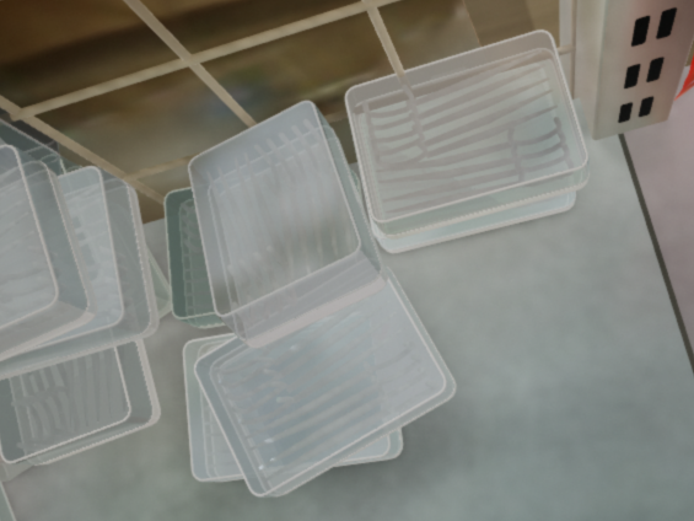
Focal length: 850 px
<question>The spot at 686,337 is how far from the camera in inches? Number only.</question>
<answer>12.6</answer>
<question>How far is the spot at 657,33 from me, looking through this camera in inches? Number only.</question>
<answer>10.3</answer>
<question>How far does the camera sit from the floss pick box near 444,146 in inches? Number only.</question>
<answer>12.0</answer>
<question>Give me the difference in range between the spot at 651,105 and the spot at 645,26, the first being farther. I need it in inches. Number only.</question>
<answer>2.5</answer>
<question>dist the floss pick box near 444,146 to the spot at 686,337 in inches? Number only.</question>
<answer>4.7</answer>
